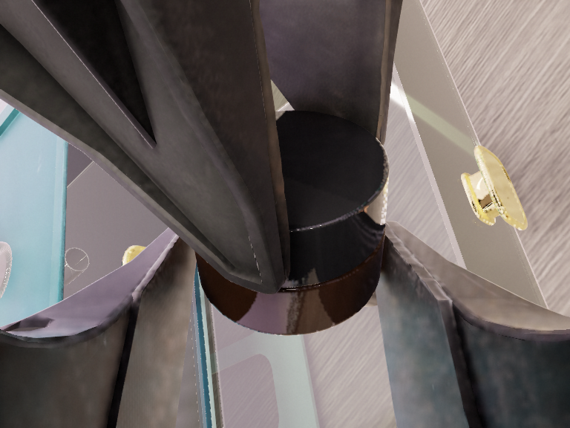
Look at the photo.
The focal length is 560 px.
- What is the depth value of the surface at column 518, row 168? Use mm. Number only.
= 284
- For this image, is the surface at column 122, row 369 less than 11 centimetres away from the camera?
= yep
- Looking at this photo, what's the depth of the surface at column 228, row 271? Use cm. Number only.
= 11.0
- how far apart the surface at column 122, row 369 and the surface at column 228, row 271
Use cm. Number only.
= 3.0
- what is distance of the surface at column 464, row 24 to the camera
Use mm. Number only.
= 330
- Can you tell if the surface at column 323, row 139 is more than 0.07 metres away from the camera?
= yep
